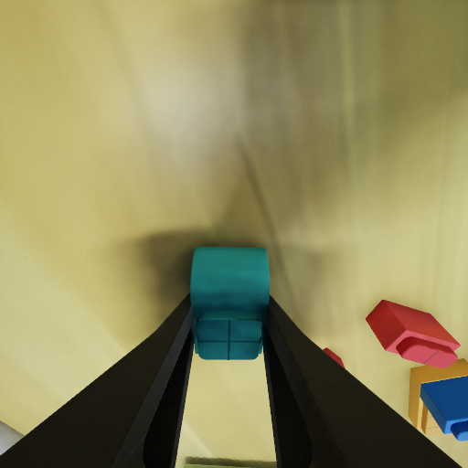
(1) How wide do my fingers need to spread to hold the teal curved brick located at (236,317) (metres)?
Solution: roughly 0.031 m
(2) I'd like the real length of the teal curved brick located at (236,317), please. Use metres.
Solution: roughly 0.050 m
